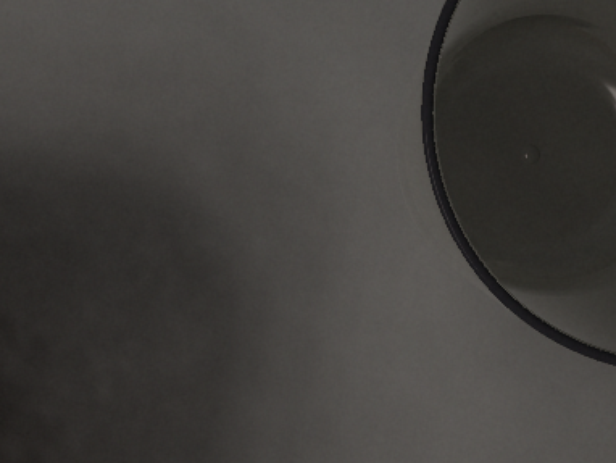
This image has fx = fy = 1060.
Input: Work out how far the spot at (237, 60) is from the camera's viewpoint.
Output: 23.4 cm
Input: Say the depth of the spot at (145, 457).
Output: 23.6 cm
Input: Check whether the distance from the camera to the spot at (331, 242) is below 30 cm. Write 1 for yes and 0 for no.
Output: 1
